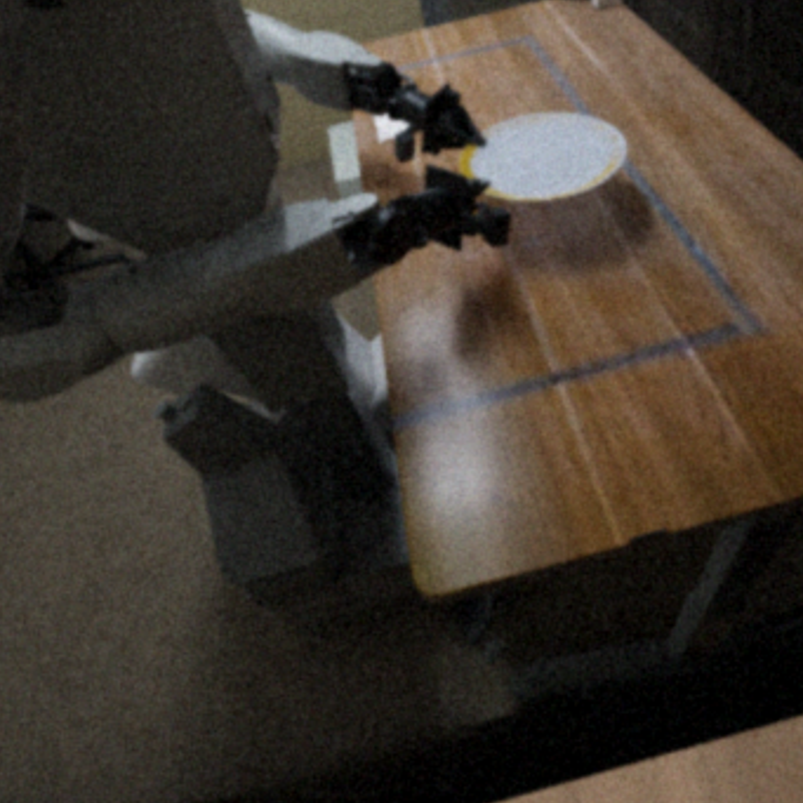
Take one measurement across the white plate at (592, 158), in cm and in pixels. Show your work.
True size: about 26.1 cm
Opposite edges: (459, 157), (625, 157)
Apparent size = 625 - 459 = 166 px
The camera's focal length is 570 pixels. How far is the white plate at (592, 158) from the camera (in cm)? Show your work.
Distance = focal length * true size / apparent size = 570 * 26.1 / 166 = 89.6 cm
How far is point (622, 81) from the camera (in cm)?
120.4
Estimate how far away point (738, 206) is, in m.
0.894
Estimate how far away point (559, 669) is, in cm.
125.5
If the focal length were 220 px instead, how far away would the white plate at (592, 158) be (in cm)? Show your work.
Distance = focal length * true size / apparent size = 220 * 26.1 / 166 = 34.6 cm
